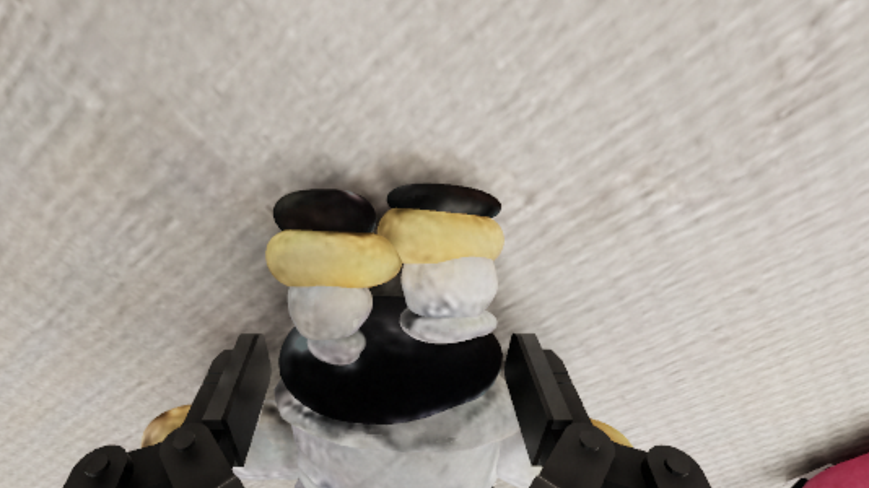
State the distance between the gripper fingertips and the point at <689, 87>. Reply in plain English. The distance separating the point at <689, 87> from the fingertips is 12.5 cm.
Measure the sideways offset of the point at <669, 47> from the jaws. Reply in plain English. The lateral offset of the point at <669, 47> from the gripper fingertips is 8.2 cm to the right.
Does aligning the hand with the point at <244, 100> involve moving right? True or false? False.
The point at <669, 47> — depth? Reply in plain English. The distance from the camera to the point at <669, 47> comes out to 12.0 cm.
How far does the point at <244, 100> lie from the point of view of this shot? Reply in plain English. The point at <244, 100> lies at roughly 12.7 cm from the camera.
